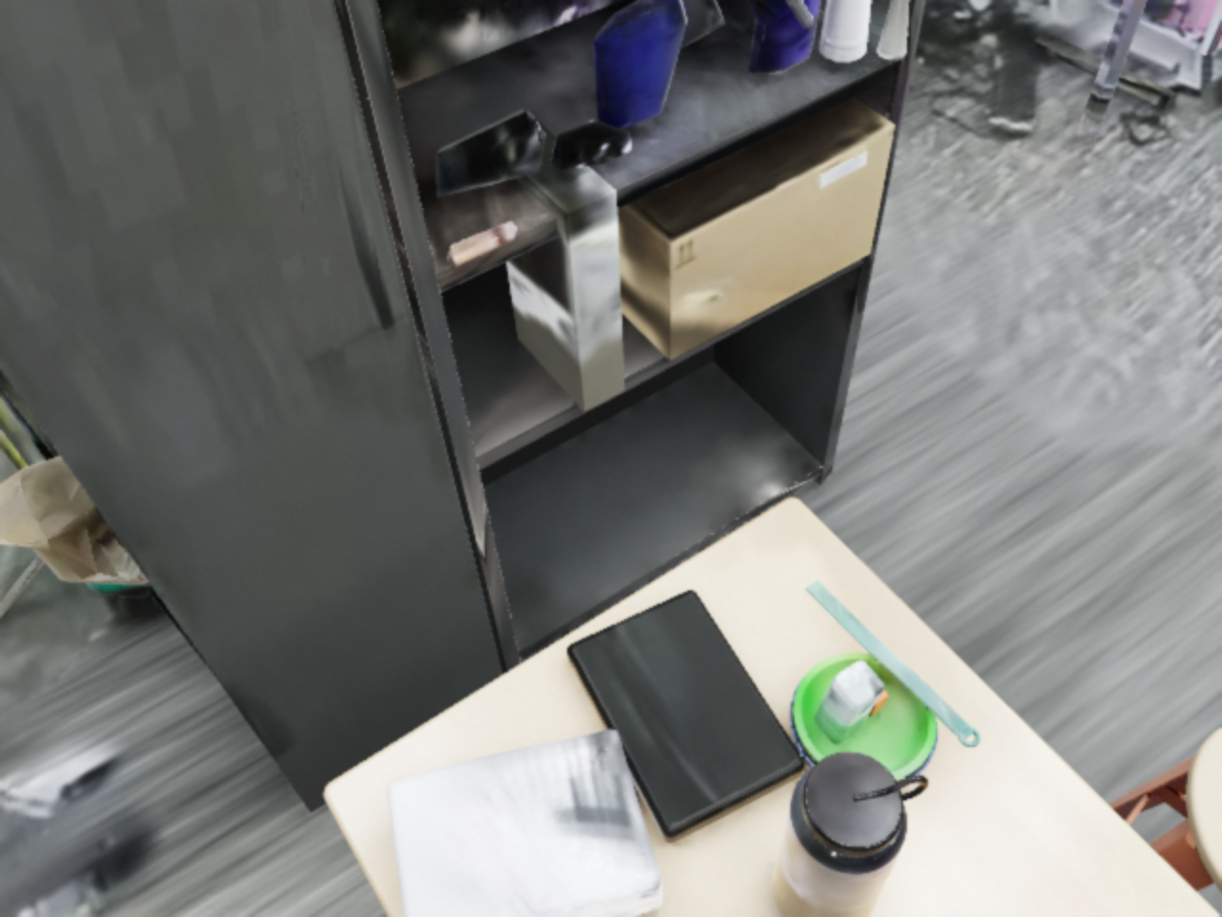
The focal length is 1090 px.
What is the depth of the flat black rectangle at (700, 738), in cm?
108.5
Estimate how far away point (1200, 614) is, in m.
2.170
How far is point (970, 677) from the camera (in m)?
1.089
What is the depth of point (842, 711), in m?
0.987
